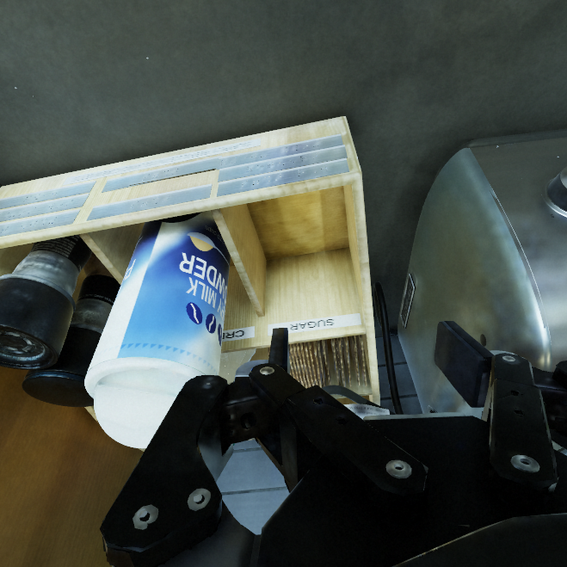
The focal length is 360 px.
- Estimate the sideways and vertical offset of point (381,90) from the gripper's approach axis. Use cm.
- right: 3.7 cm / up: 14.0 cm
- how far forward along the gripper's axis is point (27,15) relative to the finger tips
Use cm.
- 11.5 cm
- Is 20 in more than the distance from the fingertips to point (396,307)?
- yes
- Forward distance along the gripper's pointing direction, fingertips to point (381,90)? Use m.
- 0.140 m
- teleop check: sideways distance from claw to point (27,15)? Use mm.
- left: 197 mm
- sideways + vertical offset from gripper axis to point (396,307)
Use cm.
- right: 11.0 cm / down: 8.0 cm
